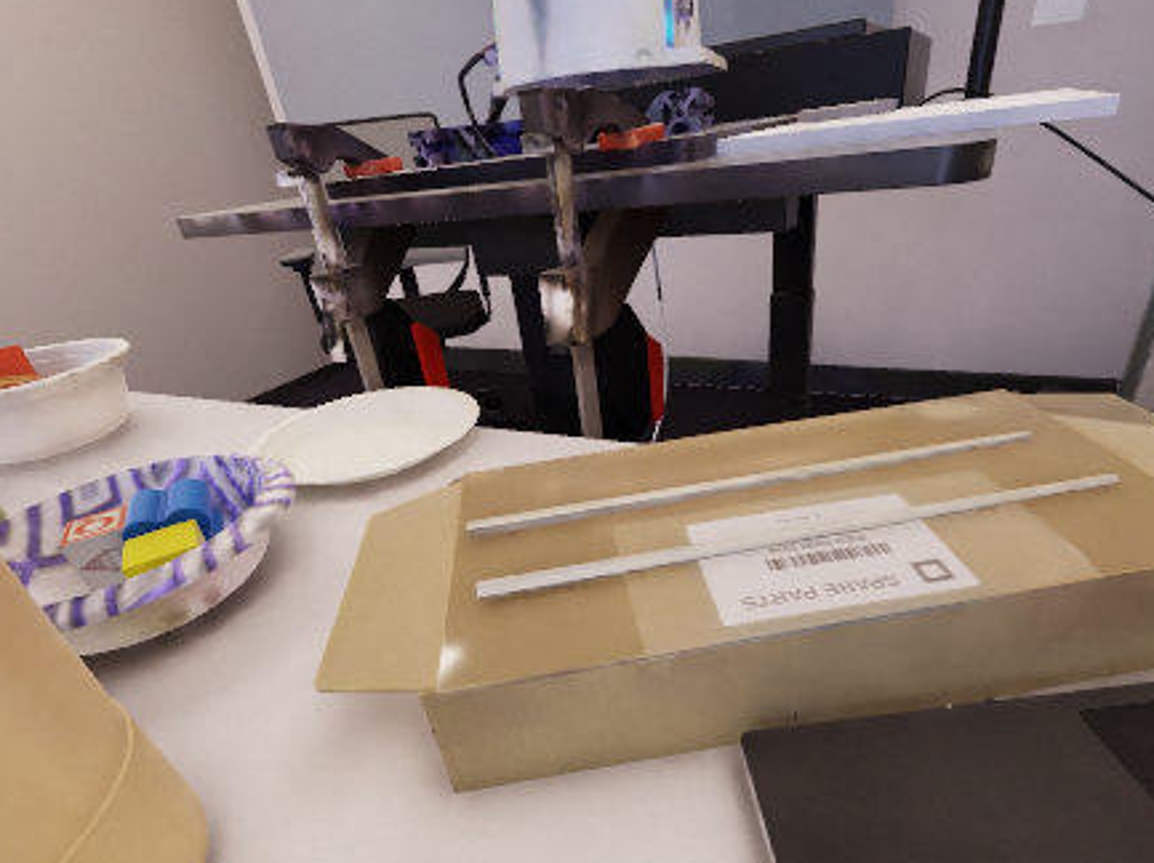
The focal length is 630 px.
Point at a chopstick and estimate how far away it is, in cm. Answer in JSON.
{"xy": [571, 574], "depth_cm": 19.7}
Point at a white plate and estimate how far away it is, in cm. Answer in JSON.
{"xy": [435, 419], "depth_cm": 45.4}
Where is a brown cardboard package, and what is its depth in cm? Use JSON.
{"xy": [939, 603], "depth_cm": 17.7}
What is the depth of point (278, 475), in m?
0.312
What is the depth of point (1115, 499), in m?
0.208
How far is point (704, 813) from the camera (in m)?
0.179
